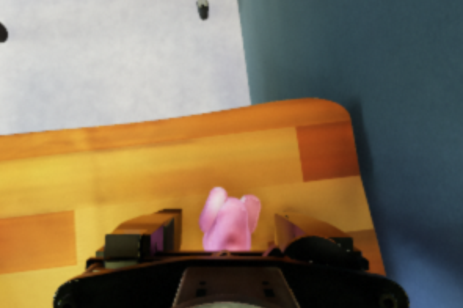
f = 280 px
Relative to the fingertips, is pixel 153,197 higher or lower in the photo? In the photo, pixel 153,197 appears higher than the fingertips.
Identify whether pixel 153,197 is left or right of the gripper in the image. Left, I think.
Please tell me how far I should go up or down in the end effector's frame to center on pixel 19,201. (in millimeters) That's 16 mm up, gripper frame.
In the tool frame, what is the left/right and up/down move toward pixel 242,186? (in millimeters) Jog 9 mm to the right and 25 mm up.
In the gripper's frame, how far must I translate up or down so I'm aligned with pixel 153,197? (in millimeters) In gripper coordinates, the vertical correction needed to align with pixel 153,197 is 18 mm up.
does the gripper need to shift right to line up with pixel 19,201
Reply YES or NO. NO
